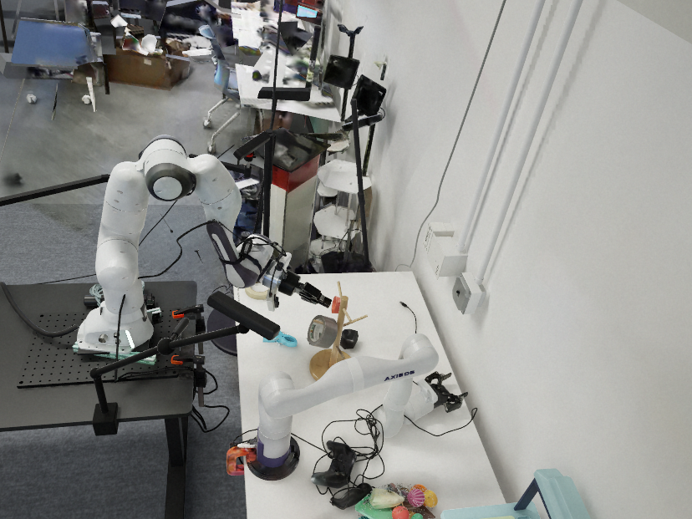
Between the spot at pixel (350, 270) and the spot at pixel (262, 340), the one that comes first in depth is the spot at pixel (262, 340).
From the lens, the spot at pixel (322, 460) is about 6 feet away.
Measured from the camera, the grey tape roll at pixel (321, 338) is 6 feet away.
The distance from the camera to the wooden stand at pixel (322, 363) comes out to 7 feet.
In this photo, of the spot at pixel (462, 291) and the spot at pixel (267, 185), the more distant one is the spot at pixel (267, 185).
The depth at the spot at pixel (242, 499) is 8 feet.
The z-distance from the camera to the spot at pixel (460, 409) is 6 feet.
